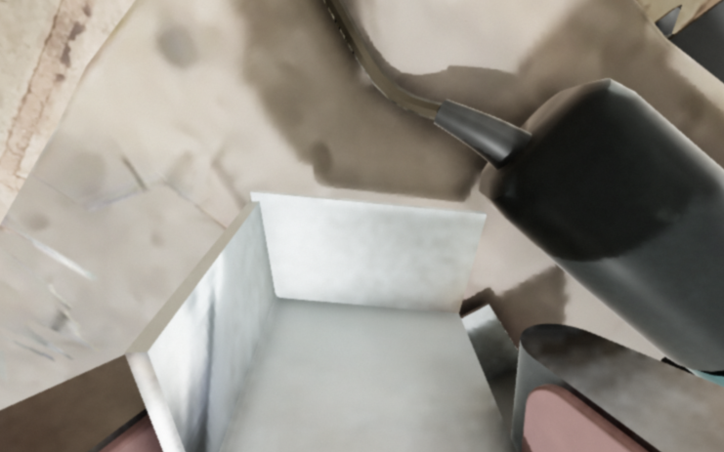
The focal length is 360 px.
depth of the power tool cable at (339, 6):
13.9 centimetres
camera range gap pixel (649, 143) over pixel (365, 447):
2.8 centimetres
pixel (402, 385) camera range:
10.0 centimetres
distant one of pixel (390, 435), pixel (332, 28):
pixel (332, 28)
